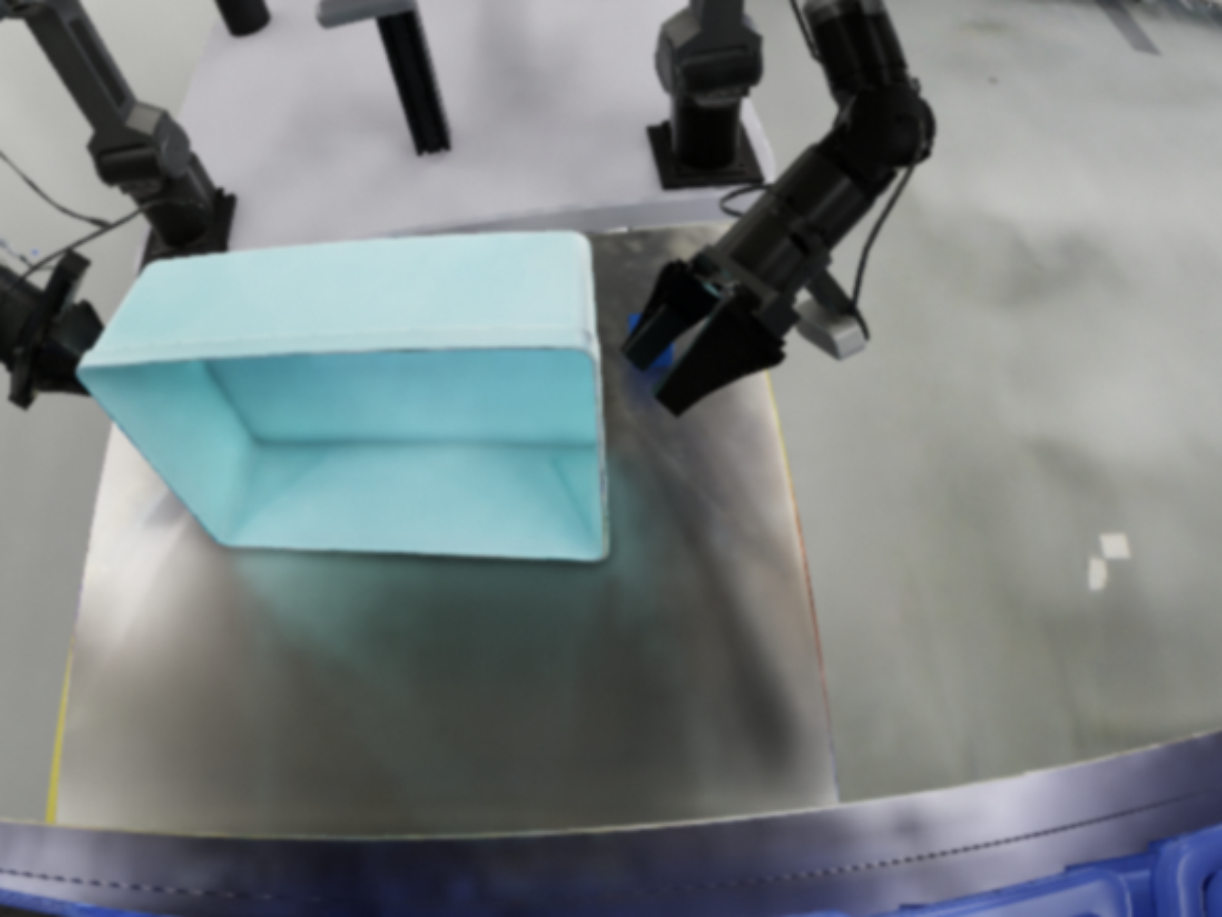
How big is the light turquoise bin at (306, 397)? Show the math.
Real span ≈ 35.8 cm
Opposite edges: (107, 414), (602, 394)
Span in pixels = √((602 − 107)² + (414 − 394)²) = 495 px
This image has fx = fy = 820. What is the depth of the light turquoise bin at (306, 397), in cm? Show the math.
Depth = focal length × real span / span in pixels = 820 × 35.8 / 495 = 59.3 cm
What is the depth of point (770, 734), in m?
0.549
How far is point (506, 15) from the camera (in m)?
0.979
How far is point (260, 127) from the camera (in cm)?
95.7
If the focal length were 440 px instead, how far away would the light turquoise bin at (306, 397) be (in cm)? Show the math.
Depth = focal length × real span / span in pixels = 440 × 35.8 / 495 = 31.8 cm
